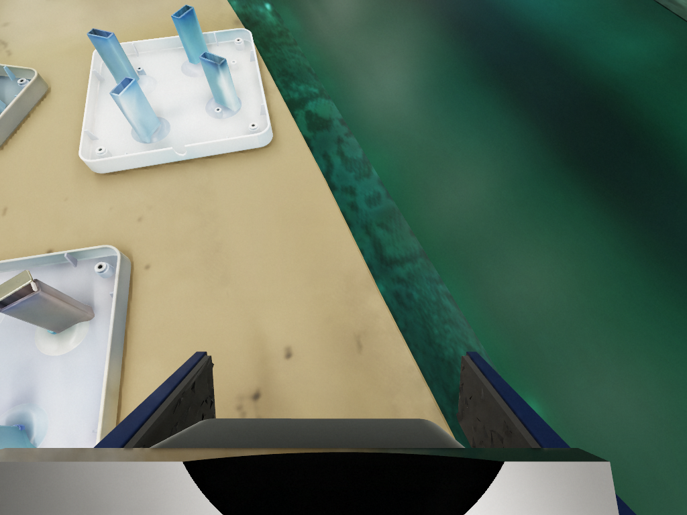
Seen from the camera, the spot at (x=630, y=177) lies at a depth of twenty-eight centimetres.
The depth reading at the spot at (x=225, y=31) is thirty-three centimetres.
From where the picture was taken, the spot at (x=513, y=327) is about twenty-two centimetres away.
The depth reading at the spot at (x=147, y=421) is eight centimetres.
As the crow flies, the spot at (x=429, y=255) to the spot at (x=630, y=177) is nineteen centimetres.
